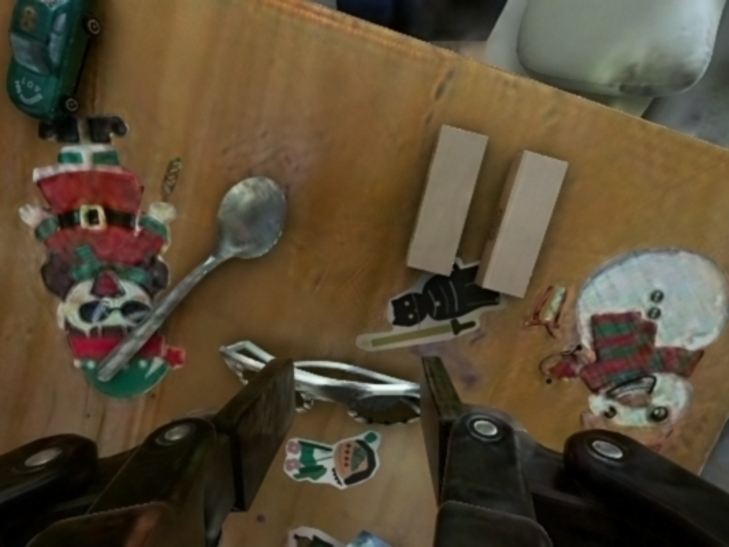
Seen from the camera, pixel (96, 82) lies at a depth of 17.6 centimetres.
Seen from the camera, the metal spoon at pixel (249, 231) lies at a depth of 18.0 centimetres.
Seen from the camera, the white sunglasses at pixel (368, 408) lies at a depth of 16.8 centimetres.
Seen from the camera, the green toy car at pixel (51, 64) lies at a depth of 16.1 centimetres.
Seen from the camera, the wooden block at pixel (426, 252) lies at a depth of 16.1 centimetres.
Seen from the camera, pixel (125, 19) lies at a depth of 17.1 centimetres.
